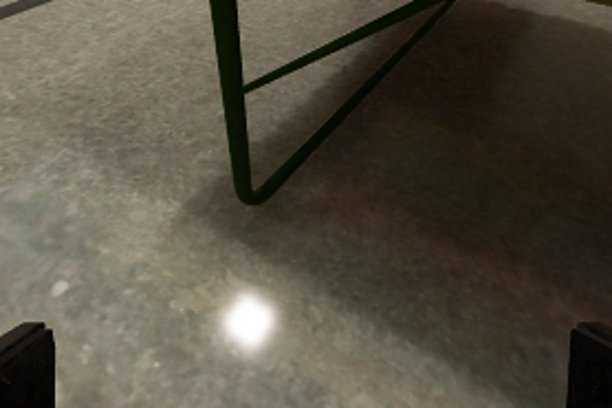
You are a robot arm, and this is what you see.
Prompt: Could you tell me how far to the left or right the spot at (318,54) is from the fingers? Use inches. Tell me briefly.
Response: 1.4 in right, more or less.

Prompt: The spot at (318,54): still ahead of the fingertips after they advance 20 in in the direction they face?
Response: No

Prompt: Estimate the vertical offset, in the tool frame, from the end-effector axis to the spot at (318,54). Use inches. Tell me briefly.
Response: Around 5.6 in up, I think.

